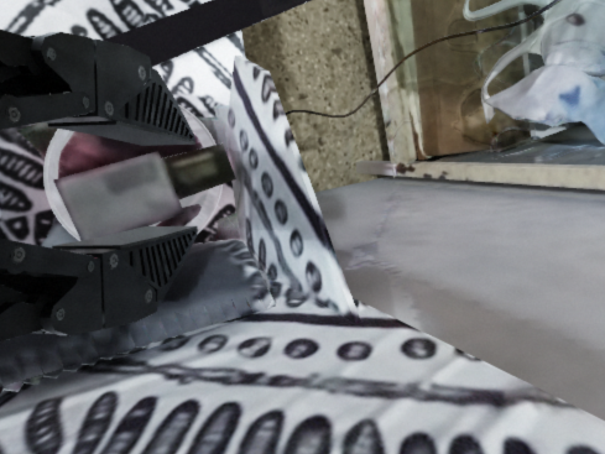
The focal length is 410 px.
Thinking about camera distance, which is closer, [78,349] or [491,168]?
[78,349]

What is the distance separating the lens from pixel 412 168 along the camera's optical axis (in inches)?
37.16

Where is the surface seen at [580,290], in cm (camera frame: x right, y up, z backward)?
(24.1, -5.3, -34.8)

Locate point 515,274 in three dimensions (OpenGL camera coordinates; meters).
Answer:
(0.211, -0.045, -0.400)

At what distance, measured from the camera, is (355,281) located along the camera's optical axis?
44.2 centimetres

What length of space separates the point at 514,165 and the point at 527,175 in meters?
0.039

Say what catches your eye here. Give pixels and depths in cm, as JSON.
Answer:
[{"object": "black screen bezel", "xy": [163, 37], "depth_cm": 22.9}, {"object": "white rectangular block", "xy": [145, 187], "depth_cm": 22.2}]

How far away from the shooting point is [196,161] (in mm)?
232

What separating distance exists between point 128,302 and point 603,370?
0.268 meters

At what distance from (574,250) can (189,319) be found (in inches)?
16.83

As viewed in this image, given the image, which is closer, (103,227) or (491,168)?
(103,227)

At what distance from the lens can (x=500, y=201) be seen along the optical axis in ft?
2.317

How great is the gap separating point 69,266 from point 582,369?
281 millimetres

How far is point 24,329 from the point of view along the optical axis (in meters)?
0.108

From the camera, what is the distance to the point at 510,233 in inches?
20.68

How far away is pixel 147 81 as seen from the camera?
15.8 centimetres

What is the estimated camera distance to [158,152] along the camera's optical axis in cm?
22.6
